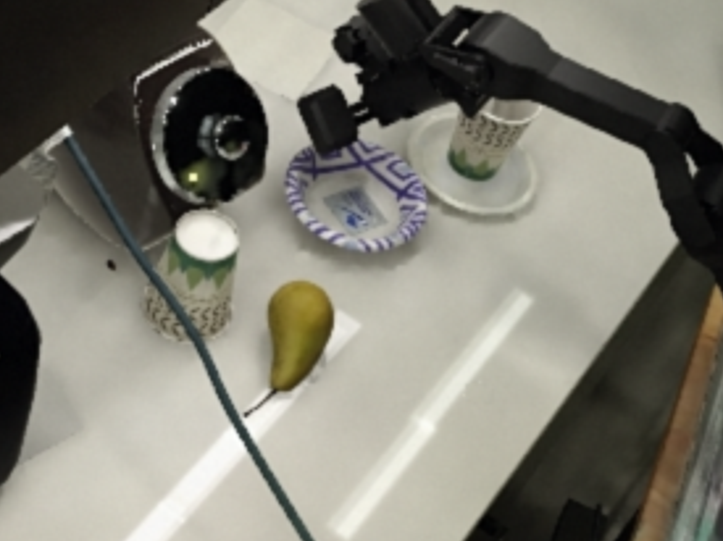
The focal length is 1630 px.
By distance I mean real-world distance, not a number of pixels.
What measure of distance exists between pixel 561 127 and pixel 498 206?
6.75 inches

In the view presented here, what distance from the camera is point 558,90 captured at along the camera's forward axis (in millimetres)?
1492

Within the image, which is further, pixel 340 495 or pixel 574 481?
pixel 574 481

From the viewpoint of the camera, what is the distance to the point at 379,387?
1593 mm

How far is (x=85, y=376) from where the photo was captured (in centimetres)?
151.8

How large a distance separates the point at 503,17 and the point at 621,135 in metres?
0.159

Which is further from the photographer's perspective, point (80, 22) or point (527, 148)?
point (527, 148)

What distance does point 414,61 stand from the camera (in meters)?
1.571

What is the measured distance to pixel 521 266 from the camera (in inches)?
68.45

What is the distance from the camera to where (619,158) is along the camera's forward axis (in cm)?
188.2

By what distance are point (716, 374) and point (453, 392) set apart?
349 millimetres

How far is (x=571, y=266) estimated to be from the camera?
5.764 feet

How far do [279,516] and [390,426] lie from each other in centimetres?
15.3

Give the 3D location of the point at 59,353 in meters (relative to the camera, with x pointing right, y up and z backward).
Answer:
(-0.279, -0.077, -1.527)

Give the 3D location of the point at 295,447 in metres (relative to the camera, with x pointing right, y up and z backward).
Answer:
(-0.061, -0.165, -1.526)

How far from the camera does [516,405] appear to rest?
162.0cm
